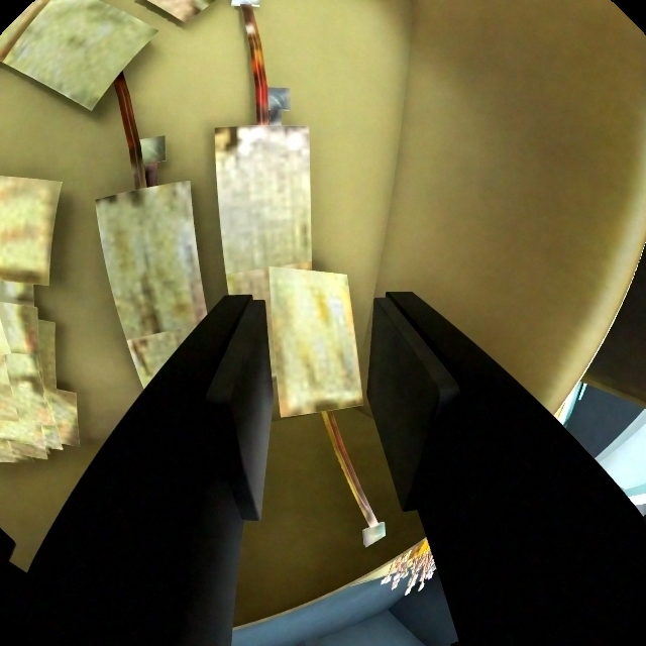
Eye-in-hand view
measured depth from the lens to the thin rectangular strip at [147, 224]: 57 millimetres.
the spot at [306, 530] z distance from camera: 69 millimetres.
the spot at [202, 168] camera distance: 60 millimetres.
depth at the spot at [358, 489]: 69 millimetres.
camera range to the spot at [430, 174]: 75 millimetres.
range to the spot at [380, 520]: 74 millimetres.
